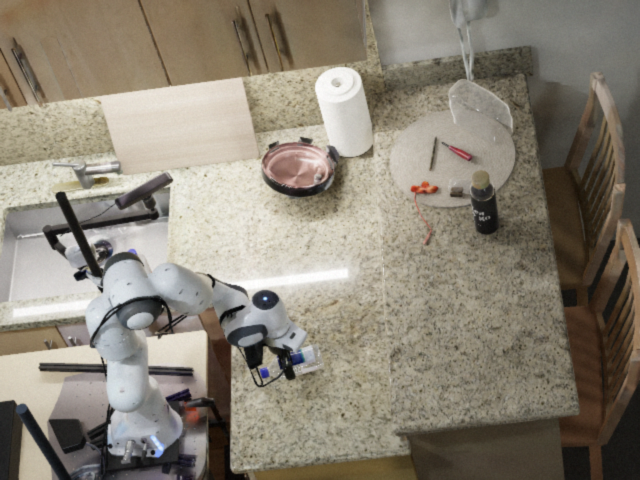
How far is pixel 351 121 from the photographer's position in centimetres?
459.2

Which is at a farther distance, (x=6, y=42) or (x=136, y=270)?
(x=6, y=42)

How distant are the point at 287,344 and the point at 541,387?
69.5 centimetres

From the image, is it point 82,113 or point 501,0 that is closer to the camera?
point 501,0

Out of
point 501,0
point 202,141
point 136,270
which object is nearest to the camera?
point 136,270

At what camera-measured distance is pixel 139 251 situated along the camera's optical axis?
16.033 feet

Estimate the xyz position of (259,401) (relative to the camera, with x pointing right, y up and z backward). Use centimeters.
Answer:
(-17.3, -46.1, -426.6)

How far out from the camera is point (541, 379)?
13.166ft

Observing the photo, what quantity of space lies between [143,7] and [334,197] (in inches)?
38.60

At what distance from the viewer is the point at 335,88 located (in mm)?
4534

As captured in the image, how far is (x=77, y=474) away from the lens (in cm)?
428.2

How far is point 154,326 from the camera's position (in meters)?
4.658

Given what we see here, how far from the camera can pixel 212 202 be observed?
473.1 centimetres

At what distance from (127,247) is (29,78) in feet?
2.992

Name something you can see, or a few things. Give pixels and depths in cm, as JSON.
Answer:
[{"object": "chair", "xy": [569, 261], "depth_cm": 462.7}, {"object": "paper towel roll", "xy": [350, 104], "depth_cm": 453.5}, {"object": "round woven placemat", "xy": [403, 168], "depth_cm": 451.7}]

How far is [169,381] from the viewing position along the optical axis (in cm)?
441.4

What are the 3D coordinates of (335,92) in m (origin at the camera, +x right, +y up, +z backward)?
(0.047, 0.447, -4.524)

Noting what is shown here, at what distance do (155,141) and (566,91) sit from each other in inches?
52.05
